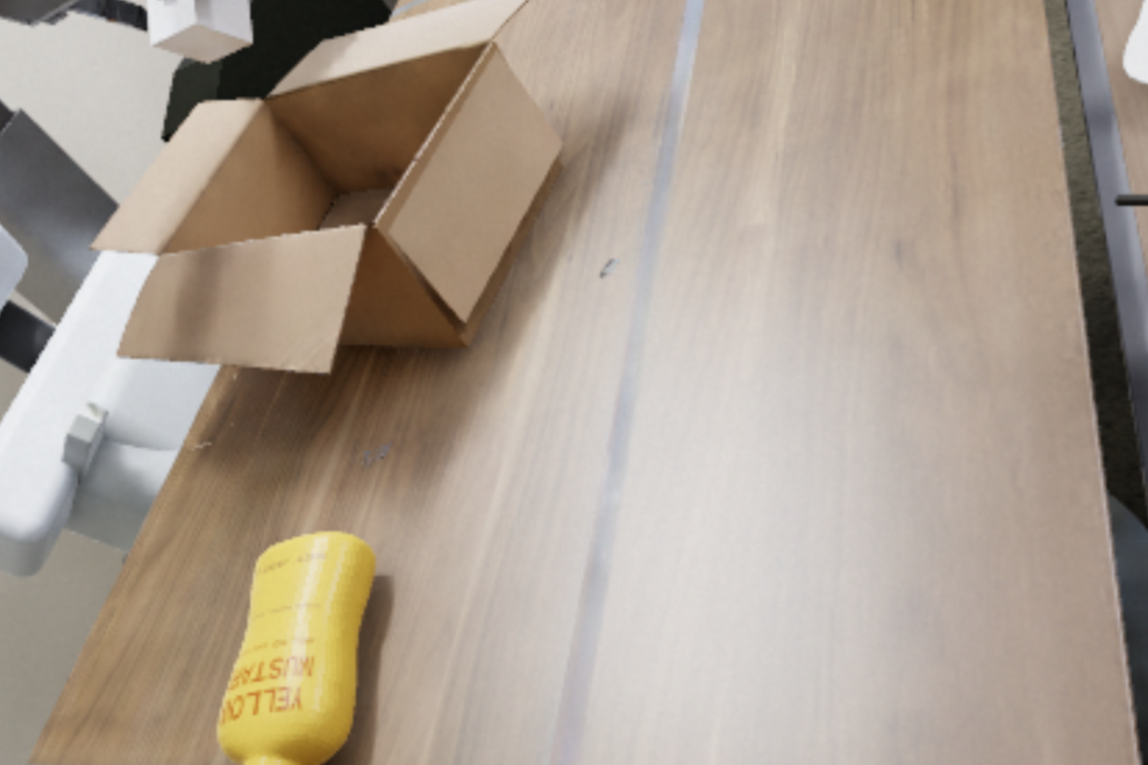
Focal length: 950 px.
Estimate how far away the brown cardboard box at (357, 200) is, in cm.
88.3
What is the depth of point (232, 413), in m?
0.905
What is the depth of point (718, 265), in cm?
66.7
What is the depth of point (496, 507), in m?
0.647
